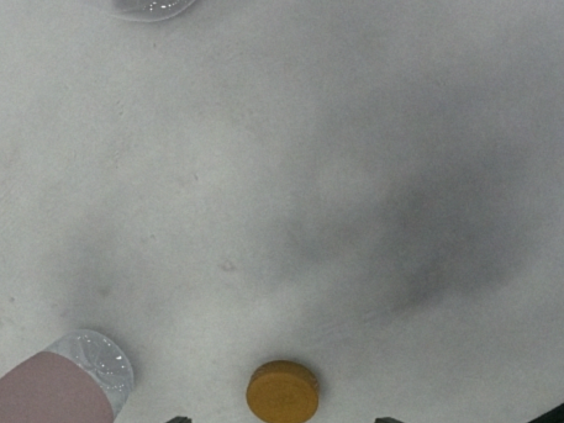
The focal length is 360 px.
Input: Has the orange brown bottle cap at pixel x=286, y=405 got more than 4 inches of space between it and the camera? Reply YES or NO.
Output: YES
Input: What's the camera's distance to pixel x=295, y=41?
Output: 15.1 centimeters
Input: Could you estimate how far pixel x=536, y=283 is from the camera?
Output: 15.2 centimeters
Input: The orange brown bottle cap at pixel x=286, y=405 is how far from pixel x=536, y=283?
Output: 14.7 centimeters
